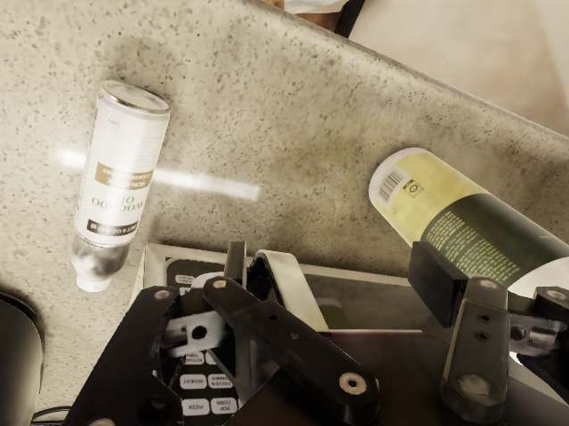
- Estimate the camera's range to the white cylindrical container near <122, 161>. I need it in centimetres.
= 24.8
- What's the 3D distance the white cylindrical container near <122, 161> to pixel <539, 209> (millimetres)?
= 532
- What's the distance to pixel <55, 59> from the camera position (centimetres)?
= 24.4
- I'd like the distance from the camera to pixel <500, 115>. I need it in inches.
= 15.8
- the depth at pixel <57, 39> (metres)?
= 0.238
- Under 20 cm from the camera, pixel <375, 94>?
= No
